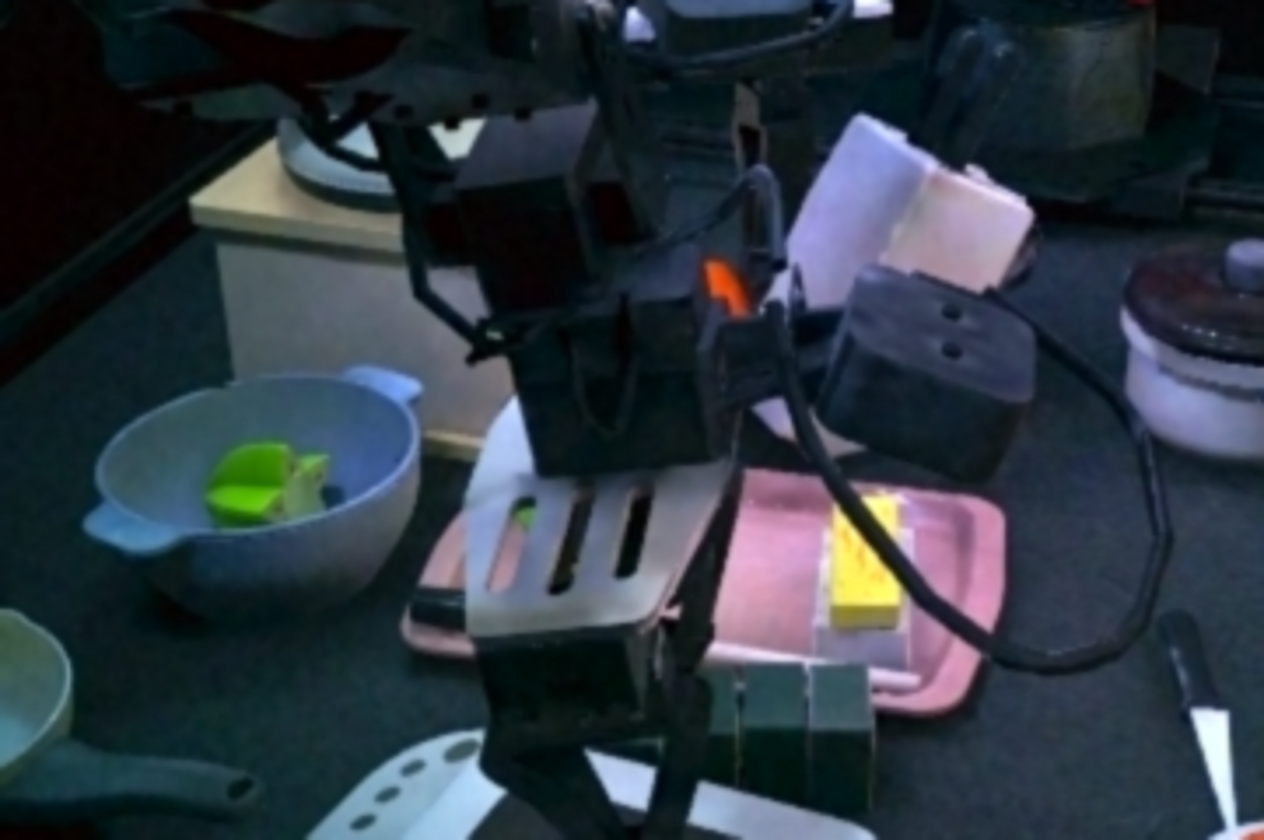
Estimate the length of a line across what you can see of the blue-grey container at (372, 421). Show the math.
True span: about 11.7 cm
Edges: (98, 495), (416, 495)
Apparent span = 416 - 98 = 318 px
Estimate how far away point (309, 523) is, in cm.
77.8
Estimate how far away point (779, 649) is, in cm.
80.2
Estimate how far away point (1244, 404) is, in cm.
91.1
